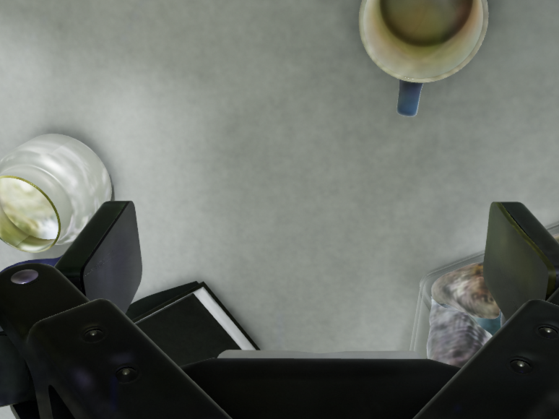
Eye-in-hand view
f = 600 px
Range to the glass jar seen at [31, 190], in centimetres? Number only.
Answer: 42.7
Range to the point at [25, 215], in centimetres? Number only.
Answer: 43.9
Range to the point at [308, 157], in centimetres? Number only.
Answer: 40.9
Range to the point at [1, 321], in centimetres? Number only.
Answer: 9.8
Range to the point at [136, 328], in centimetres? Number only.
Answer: 8.2
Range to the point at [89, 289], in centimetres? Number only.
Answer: 11.6
